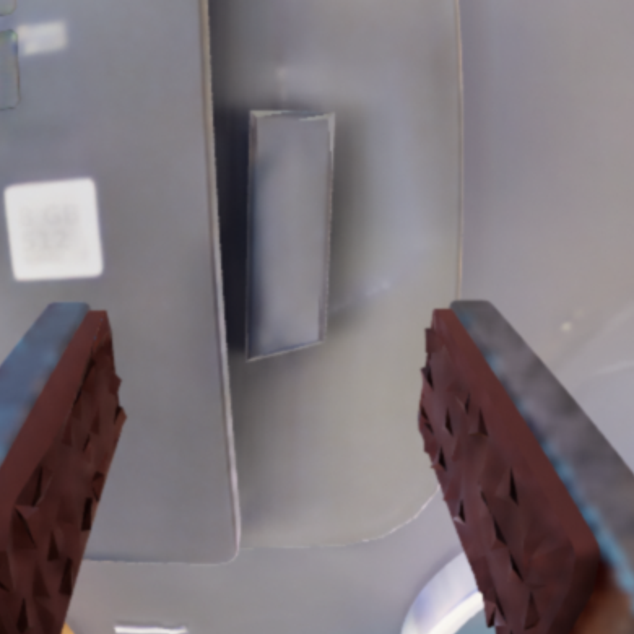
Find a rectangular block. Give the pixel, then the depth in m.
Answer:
(283, 321), 0.125 m

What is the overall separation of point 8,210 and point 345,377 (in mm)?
81

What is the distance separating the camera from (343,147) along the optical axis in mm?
124

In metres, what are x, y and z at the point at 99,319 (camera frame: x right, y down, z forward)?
(-0.024, 0.000, 0.065)

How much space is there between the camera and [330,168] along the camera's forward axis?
119 mm

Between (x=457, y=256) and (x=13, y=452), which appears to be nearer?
(x=13, y=452)

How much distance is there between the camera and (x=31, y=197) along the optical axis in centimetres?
10.8

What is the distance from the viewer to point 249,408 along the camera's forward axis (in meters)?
0.140

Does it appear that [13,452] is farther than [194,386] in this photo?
No

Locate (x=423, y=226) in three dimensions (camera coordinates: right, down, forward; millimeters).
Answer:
(23, -19, 130)

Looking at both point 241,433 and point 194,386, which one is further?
point 241,433

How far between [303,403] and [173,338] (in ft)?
0.120

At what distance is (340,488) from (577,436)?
0.350ft

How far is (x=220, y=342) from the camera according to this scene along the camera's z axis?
120 millimetres

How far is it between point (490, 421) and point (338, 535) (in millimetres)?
110

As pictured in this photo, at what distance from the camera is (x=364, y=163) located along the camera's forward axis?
12.5 cm

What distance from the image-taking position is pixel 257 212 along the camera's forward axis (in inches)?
4.68

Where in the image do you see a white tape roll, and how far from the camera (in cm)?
[441,615], 16.4 cm

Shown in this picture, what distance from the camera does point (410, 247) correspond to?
131 millimetres
